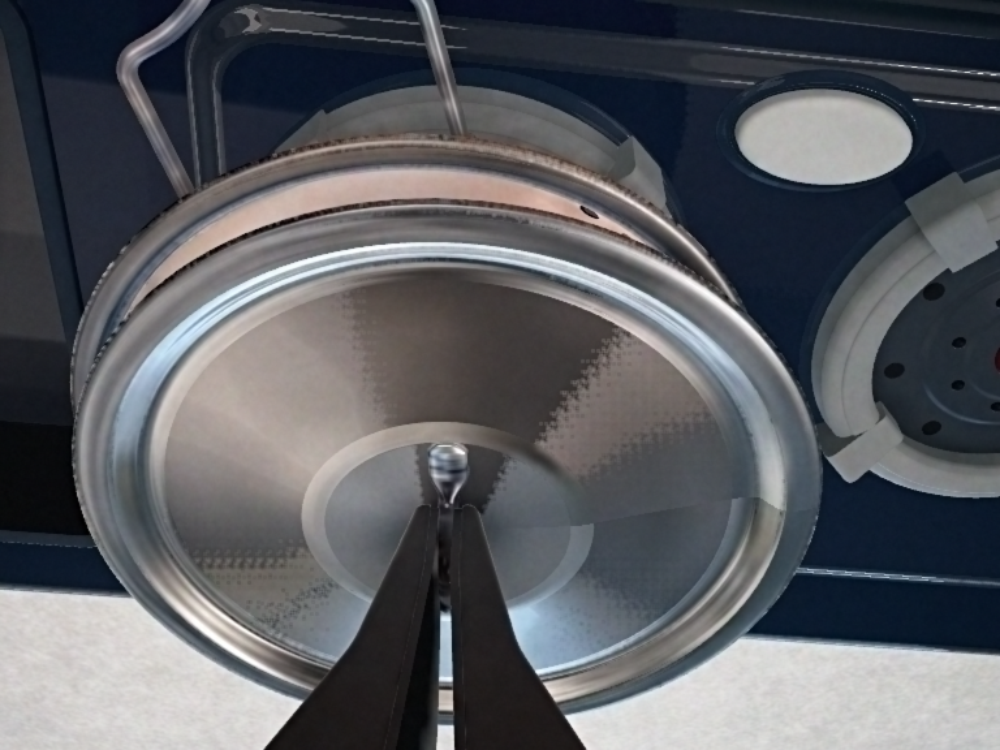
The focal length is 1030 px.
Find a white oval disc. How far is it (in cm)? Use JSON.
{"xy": [770, 141], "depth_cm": 16.9}
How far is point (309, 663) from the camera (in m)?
0.166
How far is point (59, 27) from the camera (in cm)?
16.4
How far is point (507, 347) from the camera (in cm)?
12.3
